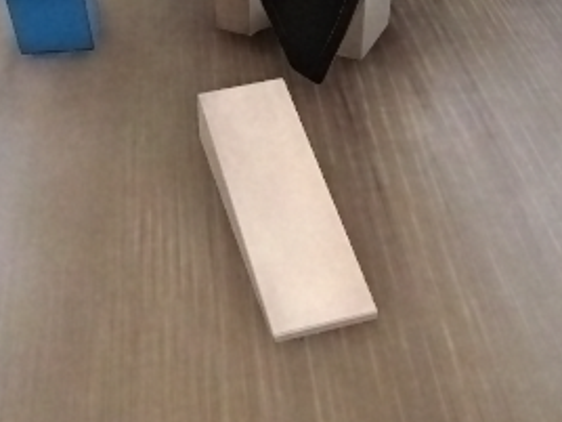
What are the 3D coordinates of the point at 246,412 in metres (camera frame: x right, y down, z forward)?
(-0.009, 0.050, 0.189)

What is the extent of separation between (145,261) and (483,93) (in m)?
0.135

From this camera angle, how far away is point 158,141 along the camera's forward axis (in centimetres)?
26.7

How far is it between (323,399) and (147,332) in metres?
0.051

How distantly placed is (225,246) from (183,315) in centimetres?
2.8

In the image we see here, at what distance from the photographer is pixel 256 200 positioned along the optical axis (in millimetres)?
228

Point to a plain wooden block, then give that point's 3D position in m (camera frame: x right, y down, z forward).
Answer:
(290, 246), at (0.002, 0.010, 0.219)

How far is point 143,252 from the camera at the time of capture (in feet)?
0.749

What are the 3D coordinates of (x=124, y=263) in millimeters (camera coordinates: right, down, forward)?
(-46, 16, 225)

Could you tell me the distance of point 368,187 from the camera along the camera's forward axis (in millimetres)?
248

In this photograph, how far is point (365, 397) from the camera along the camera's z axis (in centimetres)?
19.2

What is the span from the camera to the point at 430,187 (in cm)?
24.8

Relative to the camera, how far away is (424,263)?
8.86 inches

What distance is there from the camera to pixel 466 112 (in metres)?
0.275
